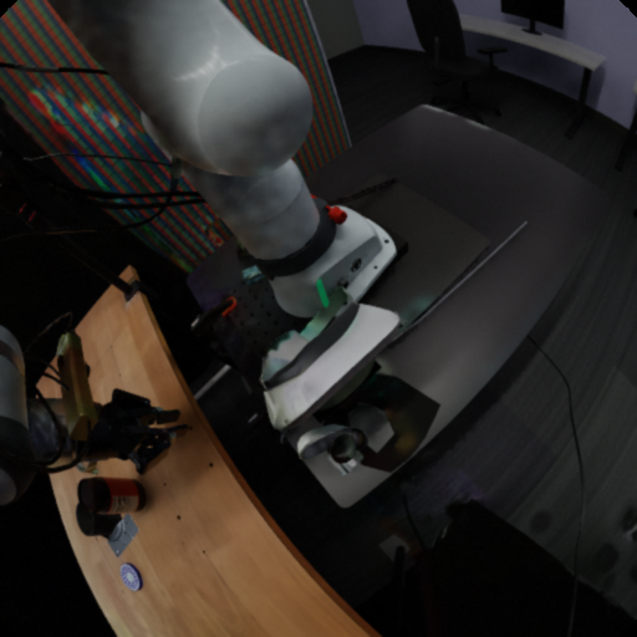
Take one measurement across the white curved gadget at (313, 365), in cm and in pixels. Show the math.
Physical size ≈ 14.6 cm
Edges: (266, 405), (383, 308)
Size in the image = √((383 − 266)² + (405 − 308)²) = 152 px
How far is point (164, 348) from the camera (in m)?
0.59
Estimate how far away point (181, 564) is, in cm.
37.7
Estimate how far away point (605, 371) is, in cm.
95.4
